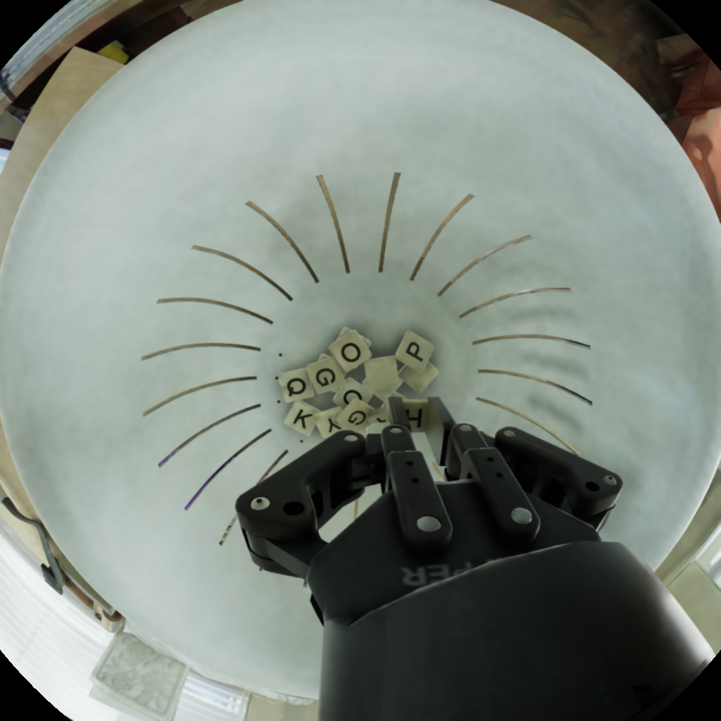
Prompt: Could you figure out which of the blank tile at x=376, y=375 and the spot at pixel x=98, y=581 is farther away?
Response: Of the two, the blank tile at x=376, y=375 and the spot at pixel x=98, y=581, the farther is the blank tile at x=376, y=375.

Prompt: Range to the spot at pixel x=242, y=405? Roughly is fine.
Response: The distance from the camera to the spot at pixel x=242, y=405 is 8in.

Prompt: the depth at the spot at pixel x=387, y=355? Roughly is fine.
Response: The depth of the spot at pixel x=387, y=355 is 8in.

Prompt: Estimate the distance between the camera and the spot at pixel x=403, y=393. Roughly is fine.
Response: In this image, the depth of the spot at pixel x=403, y=393 is roughly 8in.

